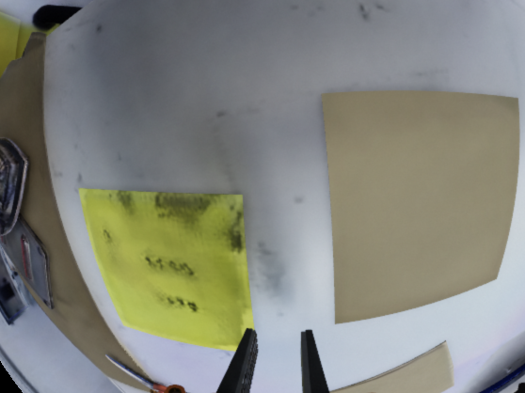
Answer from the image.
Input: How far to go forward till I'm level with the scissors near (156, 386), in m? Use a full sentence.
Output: Only counting the approach direction, the scissors near (156, 386) are forward of the fingertip plane by 0.088 m.
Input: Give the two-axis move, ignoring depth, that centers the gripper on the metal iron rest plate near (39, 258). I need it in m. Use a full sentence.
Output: You point straight at the metal iron rest plate near (39, 258) after moving 0.341 m left and 0.002 m up.
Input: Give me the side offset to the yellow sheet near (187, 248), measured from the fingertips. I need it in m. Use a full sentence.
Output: The lateral move that lines the hand up with the yellow sheet near (187, 248) is 0.074 m left.
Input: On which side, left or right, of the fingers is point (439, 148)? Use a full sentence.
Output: To reach point (439, 148), the hand has to go right.
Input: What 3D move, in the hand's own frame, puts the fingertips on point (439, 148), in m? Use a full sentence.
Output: In the gripper's frame, the offset from the fingertips to point (439, 148) is 0.119 m right, 0.135 m up and 0.014 m forward.
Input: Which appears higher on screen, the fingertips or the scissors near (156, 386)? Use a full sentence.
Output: In the image, the fingertips appear higher than the scissors near (156, 386).
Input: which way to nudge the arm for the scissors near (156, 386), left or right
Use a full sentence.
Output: Relative to the gripper, the scissors near (156, 386) are on the left.
